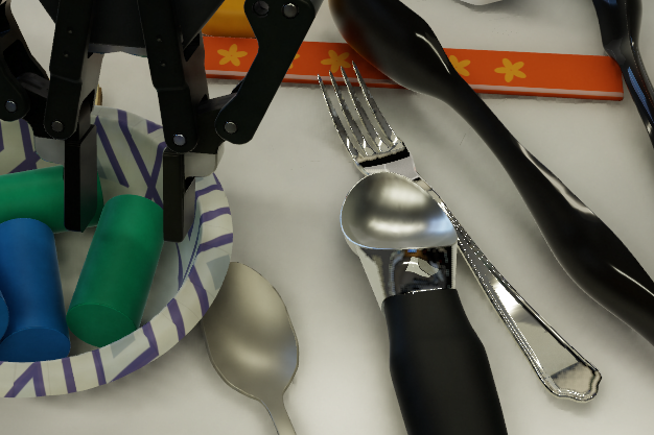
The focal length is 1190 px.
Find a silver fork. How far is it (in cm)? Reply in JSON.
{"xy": [549, 348], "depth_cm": 46.1}
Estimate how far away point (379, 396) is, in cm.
45.3
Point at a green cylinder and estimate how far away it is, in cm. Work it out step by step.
Pixel: (102, 313)
Endpoints: (94, 346), (144, 197)
Size in pixels = √((144 - 94)² + (346 - 197)²) = 157 px
Real size ≈ 6.4 cm
Depth = focal length × real size / size in pixels = 1190 × 6.4 / 157 = 48.5 cm
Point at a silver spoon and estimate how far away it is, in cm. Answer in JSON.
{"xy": [252, 338], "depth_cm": 47.1}
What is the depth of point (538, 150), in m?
0.534
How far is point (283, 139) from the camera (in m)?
0.548
